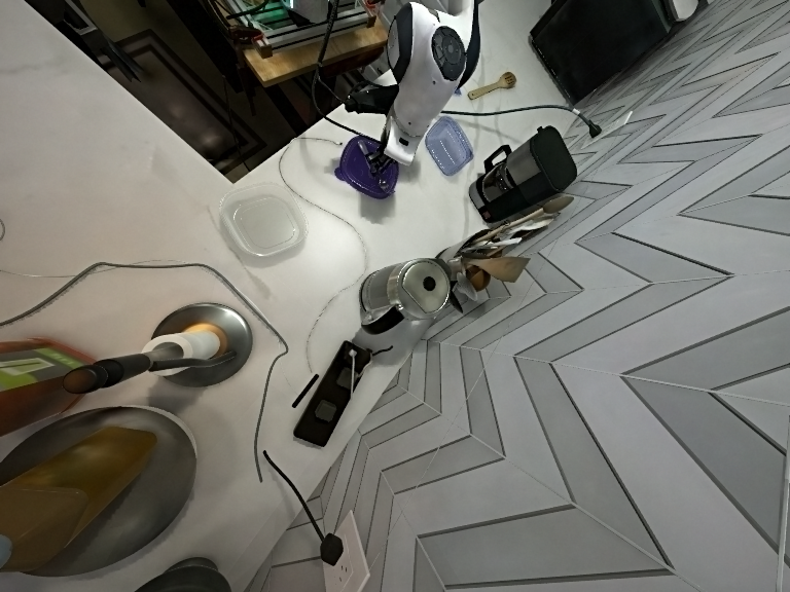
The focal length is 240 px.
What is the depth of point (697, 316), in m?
0.262
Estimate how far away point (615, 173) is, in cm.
57.4
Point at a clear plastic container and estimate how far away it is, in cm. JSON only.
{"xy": [281, 222], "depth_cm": 60.2}
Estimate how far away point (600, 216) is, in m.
0.505
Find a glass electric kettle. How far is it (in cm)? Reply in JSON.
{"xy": [413, 284], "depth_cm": 46.6}
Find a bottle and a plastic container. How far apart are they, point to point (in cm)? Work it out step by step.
Bottle: pixel (101, 460), depth ~ 36.9 cm
Plastic container: pixel (445, 146), depth ~ 75.7 cm
Offset across the image ~ 96.1 cm
Depth offset = 75.7 - 36.9 = 38.8 cm
Straight-line distance = sqrt(offset across the image**2 + depth offset**2) = sqrt(96.1**2 + 38.8**2) = 103.6 cm
